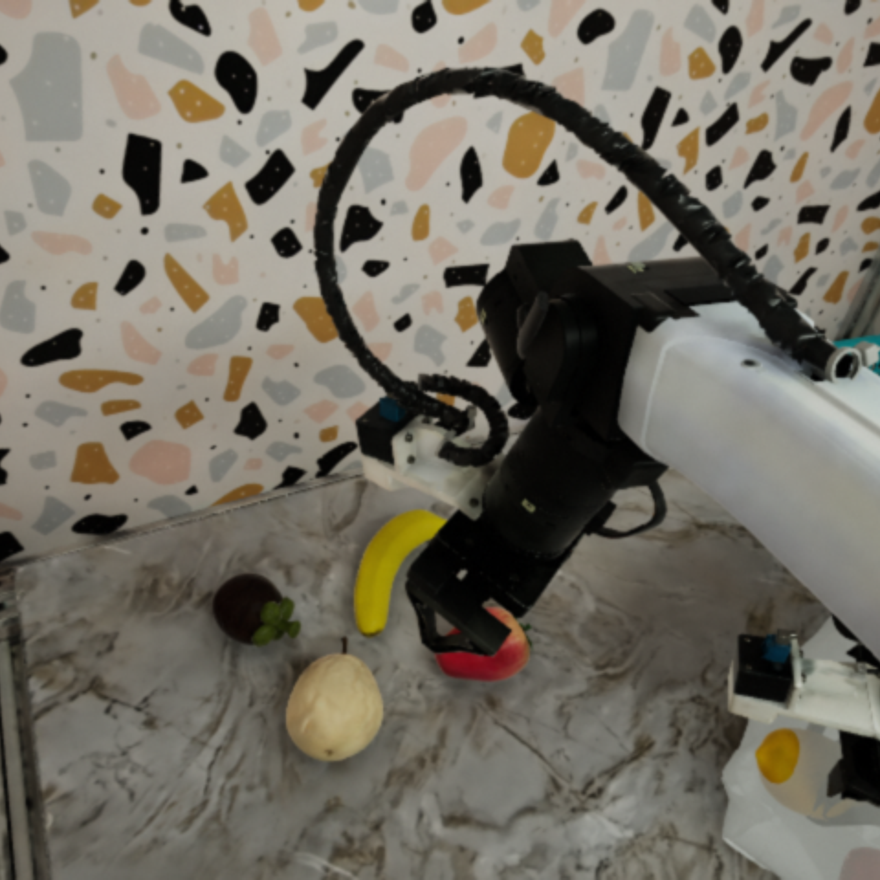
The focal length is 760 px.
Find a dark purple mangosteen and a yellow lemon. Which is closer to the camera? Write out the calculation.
Dark purple mangosteen: at (246, 620), depth: about 61.1 cm
Yellow lemon: at (785, 752), depth: about 51.7 cm
Compare the depths: 51.7 < 61.1
Closer to the camera: yellow lemon
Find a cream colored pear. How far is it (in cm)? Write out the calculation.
Position in the image: (345, 719)
Opposite edges: (293, 742), (372, 676)
Size in the image = sqrt((372 - 293)^2 + (742 - 676)^2) = 103 px
True size: about 7.3 cm
Distance = focal length * true size / size in the image = 760 * 7.3 / 103 = 53.9 cm
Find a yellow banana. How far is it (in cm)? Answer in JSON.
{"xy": [373, 602], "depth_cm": 65.7}
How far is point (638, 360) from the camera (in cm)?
27.6
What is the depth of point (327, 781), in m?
0.56
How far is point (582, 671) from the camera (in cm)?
64.5
